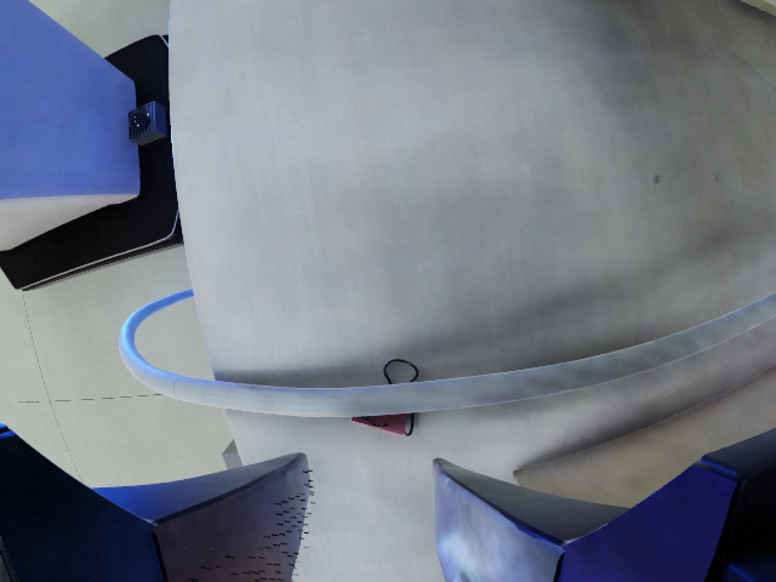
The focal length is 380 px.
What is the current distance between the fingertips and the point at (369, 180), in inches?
3.1

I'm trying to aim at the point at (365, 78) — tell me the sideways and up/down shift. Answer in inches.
0.1 left, 4.2 up

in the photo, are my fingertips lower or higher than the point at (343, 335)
Lower

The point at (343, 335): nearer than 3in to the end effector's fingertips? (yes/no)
Yes

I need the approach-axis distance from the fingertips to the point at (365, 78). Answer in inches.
0.4

